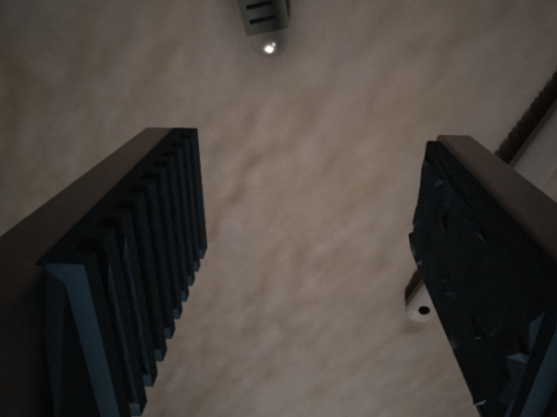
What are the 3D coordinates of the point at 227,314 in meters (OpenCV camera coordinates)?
(-0.020, 0.042, 0.168)

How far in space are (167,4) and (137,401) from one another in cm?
10.8

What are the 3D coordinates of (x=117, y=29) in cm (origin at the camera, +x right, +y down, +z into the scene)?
(-4.7, -5.3, 12.3)

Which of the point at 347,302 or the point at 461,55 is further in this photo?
the point at 347,302

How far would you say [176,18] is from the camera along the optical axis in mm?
120

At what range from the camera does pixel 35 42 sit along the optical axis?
0.13 metres

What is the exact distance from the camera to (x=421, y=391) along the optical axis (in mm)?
178

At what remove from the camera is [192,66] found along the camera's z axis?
0.13m

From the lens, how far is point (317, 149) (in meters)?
0.13

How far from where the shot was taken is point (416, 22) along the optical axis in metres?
0.12

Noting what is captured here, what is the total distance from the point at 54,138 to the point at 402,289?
0.437ft

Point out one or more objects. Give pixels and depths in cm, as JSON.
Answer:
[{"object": "silver razor handle", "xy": [260, 11], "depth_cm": 10.6}]

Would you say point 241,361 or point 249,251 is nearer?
point 249,251

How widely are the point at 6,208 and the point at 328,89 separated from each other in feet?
0.40

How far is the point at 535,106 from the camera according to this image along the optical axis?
0.401 feet

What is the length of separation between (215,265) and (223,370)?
0.173 ft

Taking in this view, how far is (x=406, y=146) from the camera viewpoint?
0.13 m

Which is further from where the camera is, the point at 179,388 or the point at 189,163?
the point at 179,388
